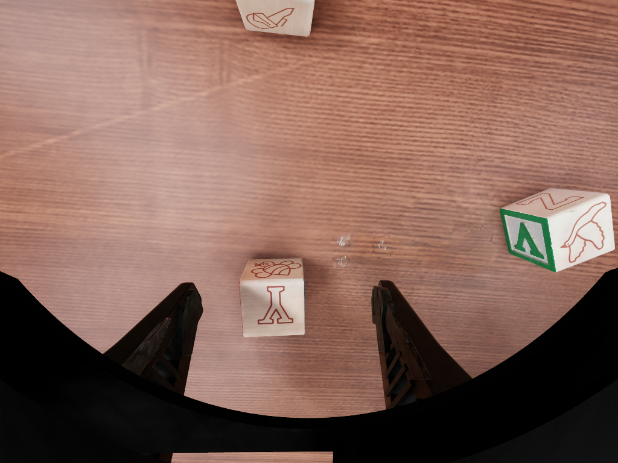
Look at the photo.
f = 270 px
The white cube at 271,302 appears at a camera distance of 123 mm.
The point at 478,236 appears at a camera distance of 154 mm.
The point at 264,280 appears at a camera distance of 121 mm.
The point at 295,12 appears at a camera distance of 104 mm.
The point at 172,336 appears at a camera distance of 87 mm.
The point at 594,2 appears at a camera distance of 128 mm.
